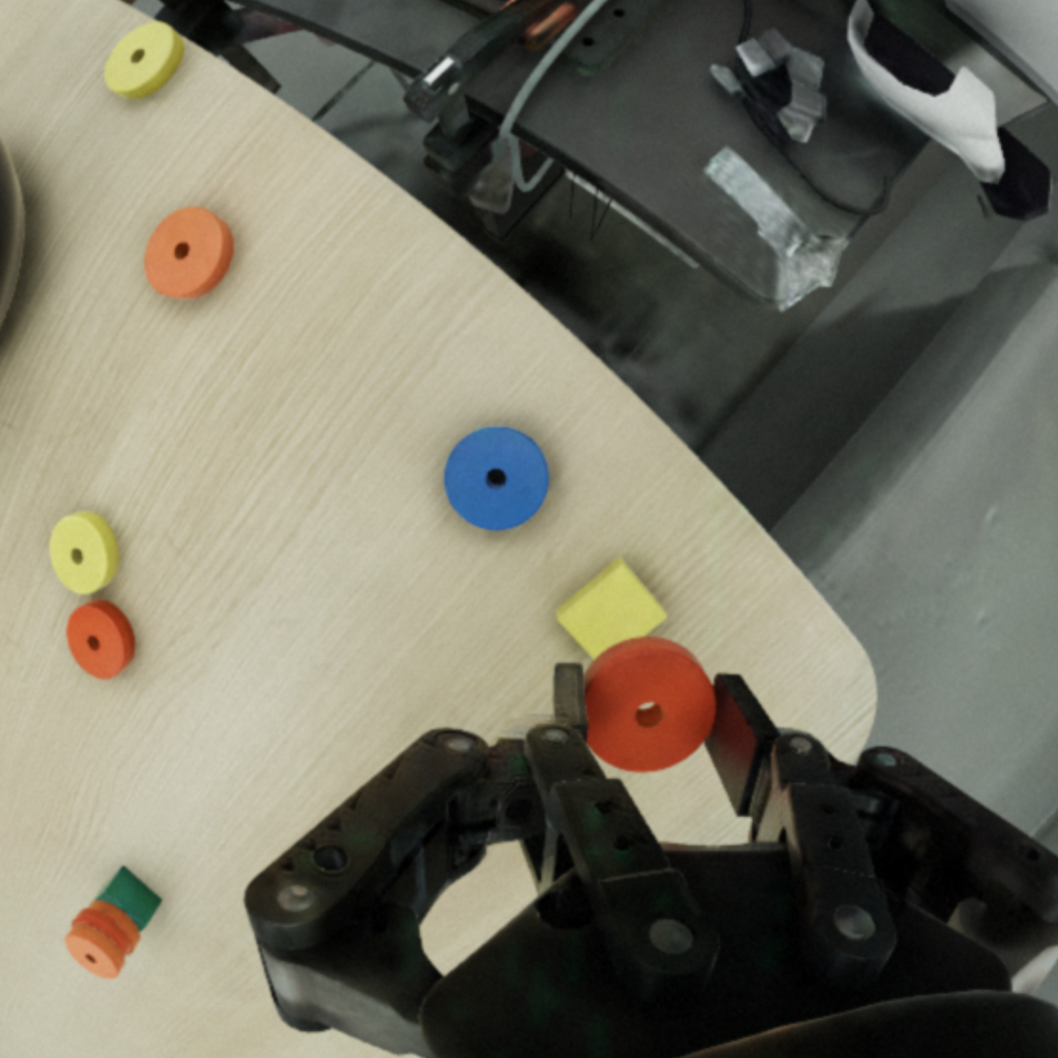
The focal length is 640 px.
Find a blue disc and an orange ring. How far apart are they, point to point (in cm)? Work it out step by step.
Blue disc: at (483, 449), depth ≈ 21.4 cm
Orange ring: at (171, 270), depth ≈ 18.7 cm
Gap across the image ≈ 14.0 cm
Depth gap = 21.4 − 18.7 = 2.7 cm
Total distance = √(gap across the image² + depth gap²) = √(14.0² + 2.7²) = 14.3 cm
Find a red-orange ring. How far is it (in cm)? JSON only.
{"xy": [671, 679], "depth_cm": 15.8}
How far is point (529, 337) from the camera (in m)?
0.21
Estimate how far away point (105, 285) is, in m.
0.20
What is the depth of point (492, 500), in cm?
22.1
